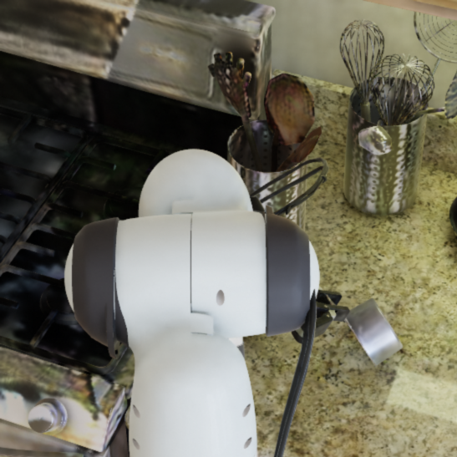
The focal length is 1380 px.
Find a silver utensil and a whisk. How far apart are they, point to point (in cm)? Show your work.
Silver utensil: pixel (382, 144), depth ~ 190.0 cm
Whisk: pixel (404, 63), depth ~ 192.4 cm
Offset across the image ~ 12.0 cm
Depth offset = 192.4 - 190.0 = 2.4 cm
Distance = sqrt(offset across the image**2 + depth offset**2) = sqrt(12.0**2 + 2.4**2) = 12.2 cm
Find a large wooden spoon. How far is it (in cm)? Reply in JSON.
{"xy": [288, 110], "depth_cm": 195.4}
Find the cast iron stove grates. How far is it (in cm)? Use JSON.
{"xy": [58, 231], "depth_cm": 204.4}
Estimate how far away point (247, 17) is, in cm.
199.1
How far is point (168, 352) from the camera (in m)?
1.13
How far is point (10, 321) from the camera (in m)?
1.95
